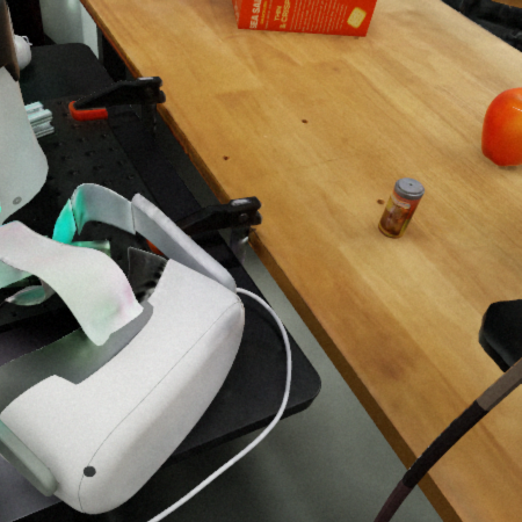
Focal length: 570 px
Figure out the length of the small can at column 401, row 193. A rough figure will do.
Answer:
0.06 m
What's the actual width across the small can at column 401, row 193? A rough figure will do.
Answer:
0.03 m
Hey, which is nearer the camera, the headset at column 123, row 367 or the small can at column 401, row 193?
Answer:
the headset
